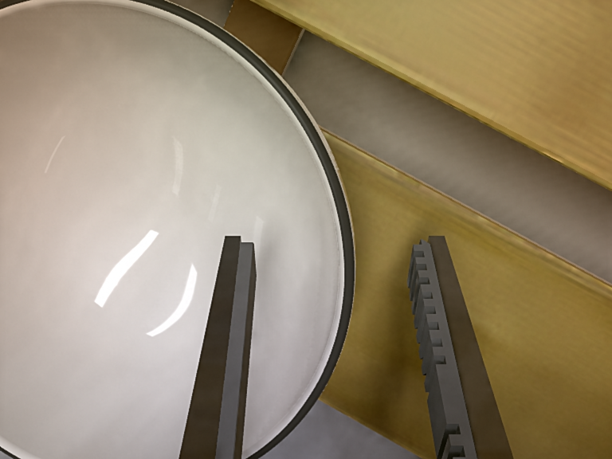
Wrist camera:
Please determine how far apart pixel (141, 431) and pixel (366, 119) are. In centimetres, please. Digits only.
15.4
How far away does pixel (439, 355) sit from the point where this was shot? In centimetres, please. Digits only.
11.4
Tell me if pixel (366, 119) is farther away than pixel (176, 365). Reply YES or NO.
YES
